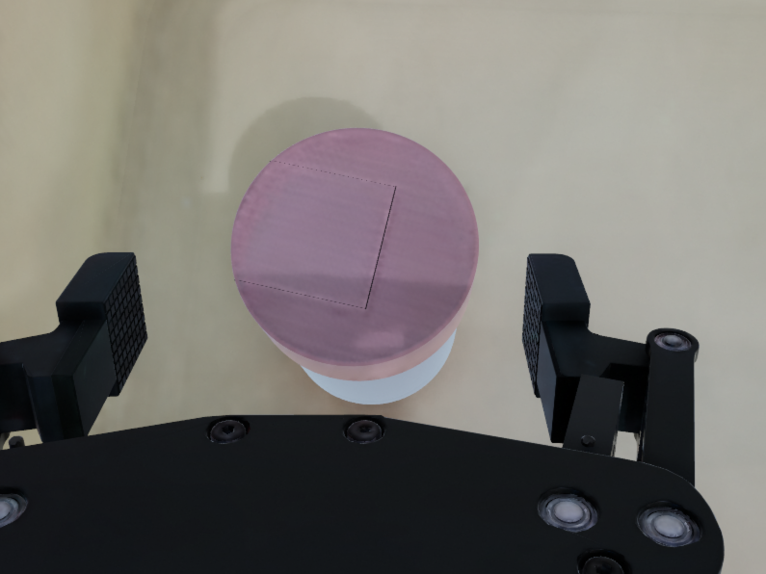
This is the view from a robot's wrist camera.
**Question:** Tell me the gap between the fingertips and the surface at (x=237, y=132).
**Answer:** approximately 12.8 cm

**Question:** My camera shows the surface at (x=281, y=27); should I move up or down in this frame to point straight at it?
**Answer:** up

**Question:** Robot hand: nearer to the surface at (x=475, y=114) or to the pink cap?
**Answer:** the pink cap

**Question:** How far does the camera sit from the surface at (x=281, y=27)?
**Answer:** approximately 27.9 cm

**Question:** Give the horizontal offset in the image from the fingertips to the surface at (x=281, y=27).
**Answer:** left: 2.7 cm

